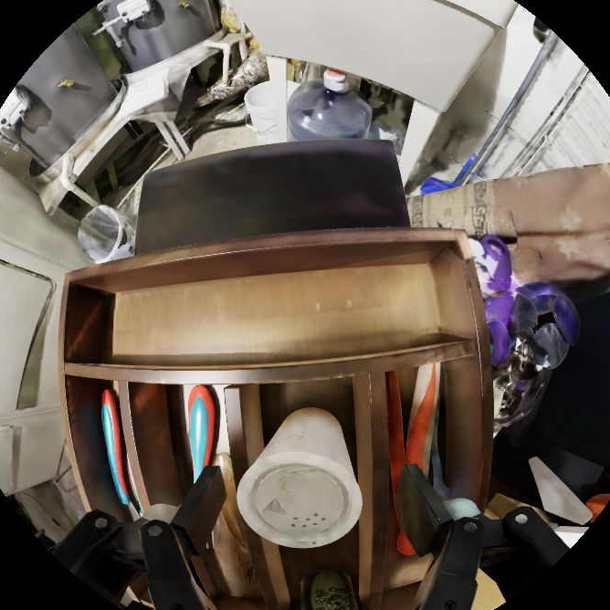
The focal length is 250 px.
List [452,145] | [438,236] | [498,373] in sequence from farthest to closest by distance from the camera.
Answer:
[452,145]
[498,373]
[438,236]

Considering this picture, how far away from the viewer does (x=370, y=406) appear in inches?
4.42

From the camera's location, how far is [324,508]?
0.212ft

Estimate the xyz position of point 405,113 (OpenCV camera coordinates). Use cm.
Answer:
(43.3, -82.1, 78.9)

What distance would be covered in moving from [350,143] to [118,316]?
0.789 feet

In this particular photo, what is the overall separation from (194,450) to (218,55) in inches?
69.69

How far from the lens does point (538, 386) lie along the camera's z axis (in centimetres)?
36.9

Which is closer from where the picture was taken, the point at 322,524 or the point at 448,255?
the point at 322,524

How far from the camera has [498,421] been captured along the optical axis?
41.5 cm

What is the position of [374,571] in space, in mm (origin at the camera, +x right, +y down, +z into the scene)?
(42, 167, 87)

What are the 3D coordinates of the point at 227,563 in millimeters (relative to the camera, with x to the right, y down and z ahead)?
(-65, 216, 120)

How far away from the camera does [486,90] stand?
468mm

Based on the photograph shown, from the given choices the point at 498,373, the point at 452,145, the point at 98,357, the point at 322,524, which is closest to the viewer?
the point at 322,524

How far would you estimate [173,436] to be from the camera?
0.147m

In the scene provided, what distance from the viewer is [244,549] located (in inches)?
4.82

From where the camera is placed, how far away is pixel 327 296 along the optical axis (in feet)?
0.551

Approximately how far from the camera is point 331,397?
15.3cm

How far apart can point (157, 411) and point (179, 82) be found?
3.737ft

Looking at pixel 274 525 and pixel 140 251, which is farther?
pixel 140 251

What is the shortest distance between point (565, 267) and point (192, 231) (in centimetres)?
77.6

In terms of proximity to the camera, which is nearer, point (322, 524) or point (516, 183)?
point (322, 524)

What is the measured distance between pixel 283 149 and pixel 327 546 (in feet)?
1.036

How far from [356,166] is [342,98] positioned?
1.911 feet
